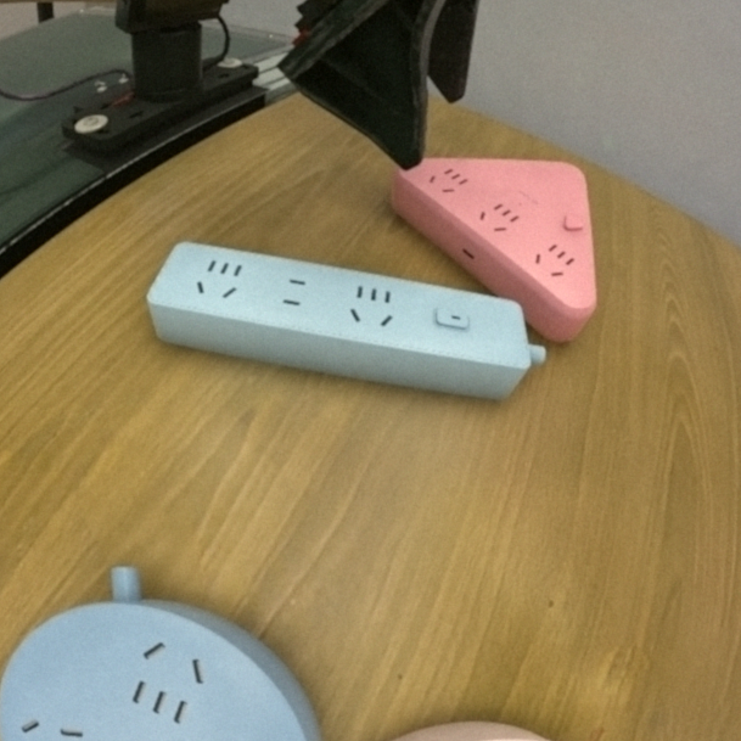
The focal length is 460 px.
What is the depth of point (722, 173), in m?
0.420
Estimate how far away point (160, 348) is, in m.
0.198
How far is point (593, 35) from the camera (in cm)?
40.3
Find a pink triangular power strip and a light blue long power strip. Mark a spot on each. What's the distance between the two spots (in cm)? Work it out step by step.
Pink triangular power strip: pixel (470, 201), depth: about 26.2 cm
Light blue long power strip: pixel (402, 313), depth: about 20.0 cm
Gap in the image plane: about 8.0 cm
Depth gap = 26.2 - 20.0 = 6.2 cm
Straight-line distance = sqrt(gap in the image plane^2 + depth gap^2) = sqrt(8.0^2 + 6.2^2) = 10.1 cm
